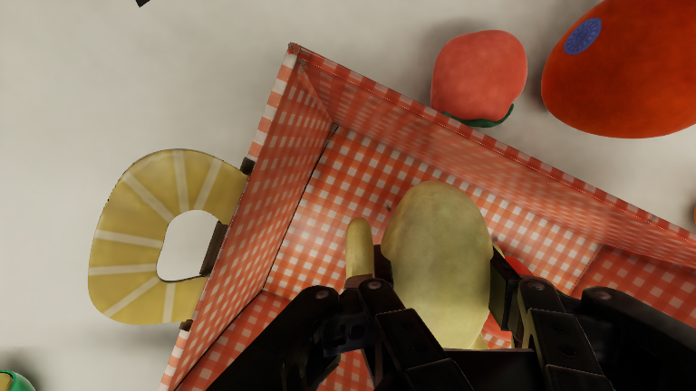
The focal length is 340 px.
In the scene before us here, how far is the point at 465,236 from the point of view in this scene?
0.445 ft

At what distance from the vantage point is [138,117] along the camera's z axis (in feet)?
0.744

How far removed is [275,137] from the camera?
142 mm

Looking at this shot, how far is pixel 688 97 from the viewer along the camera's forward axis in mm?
158

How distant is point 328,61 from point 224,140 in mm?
129

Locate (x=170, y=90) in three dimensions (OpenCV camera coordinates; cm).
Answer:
(-11.5, -6.9, 22.3)

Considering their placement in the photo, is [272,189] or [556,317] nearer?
[556,317]

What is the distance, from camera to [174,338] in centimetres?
26.6

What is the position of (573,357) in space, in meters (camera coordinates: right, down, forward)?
(0.053, 0.038, 0.080)

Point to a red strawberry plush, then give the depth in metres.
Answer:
[494, 59], 0.180 metres

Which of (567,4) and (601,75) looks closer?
(601,75)

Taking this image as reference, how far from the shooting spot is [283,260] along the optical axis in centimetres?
23.9

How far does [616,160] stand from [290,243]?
235mm

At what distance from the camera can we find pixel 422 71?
22.3cm

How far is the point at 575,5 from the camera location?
0.707 ft

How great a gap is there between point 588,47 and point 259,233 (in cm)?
19.7

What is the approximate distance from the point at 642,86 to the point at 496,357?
15.6cm

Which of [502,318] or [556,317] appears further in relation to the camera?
[502,318]
